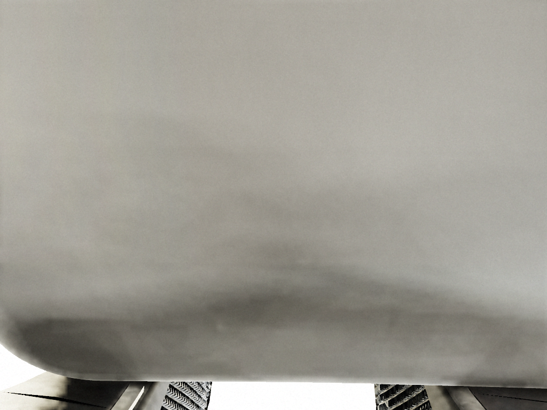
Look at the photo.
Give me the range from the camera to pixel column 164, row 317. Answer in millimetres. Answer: About 64 millimetres.
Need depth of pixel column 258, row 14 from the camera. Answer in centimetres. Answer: Close to 3.8 centimetres.
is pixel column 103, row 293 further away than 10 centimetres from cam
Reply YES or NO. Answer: NO.
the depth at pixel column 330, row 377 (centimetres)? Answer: I'd estimate 7.2 centimetres.
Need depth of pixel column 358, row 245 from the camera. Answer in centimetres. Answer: It's 5.4 centimetres away.
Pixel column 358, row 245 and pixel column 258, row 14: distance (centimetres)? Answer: About 2.3 centimetres.
